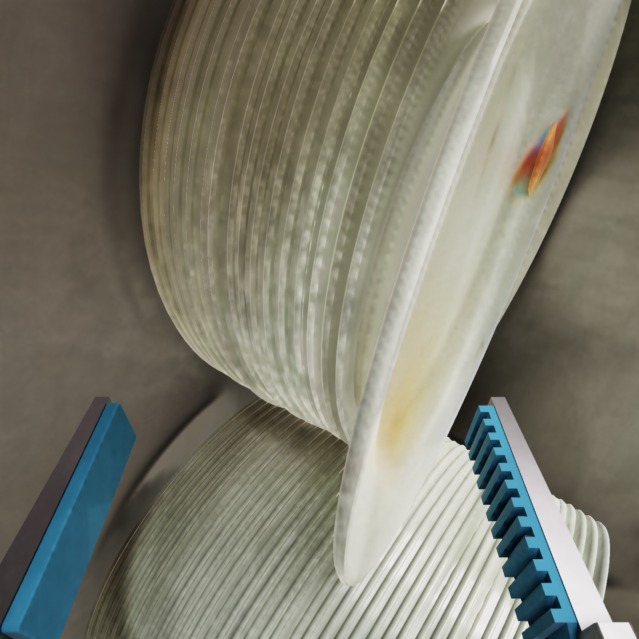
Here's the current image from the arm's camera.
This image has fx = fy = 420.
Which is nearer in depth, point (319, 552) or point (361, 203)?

point (361, 203)

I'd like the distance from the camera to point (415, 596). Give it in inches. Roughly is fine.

approximately 7 in

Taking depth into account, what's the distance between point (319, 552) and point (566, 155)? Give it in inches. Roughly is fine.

approximately 11 in

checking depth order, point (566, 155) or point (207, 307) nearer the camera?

point (207, 307)

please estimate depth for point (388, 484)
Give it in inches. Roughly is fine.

approximately 6 in

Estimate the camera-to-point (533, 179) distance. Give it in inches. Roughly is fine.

approximately 8 in

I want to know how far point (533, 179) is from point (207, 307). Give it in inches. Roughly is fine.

approximately 7 in

